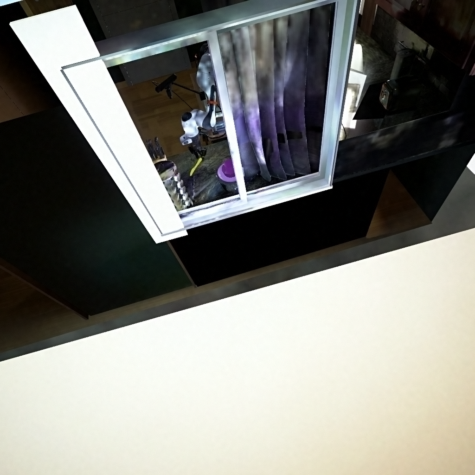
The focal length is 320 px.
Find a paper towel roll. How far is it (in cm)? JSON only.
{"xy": [401, 59], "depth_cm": 211.0}
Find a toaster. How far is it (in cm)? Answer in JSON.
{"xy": [400, 94], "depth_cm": 211.2}
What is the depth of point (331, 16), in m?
1.283
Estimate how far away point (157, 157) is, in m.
2.016
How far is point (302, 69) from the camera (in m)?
1.406
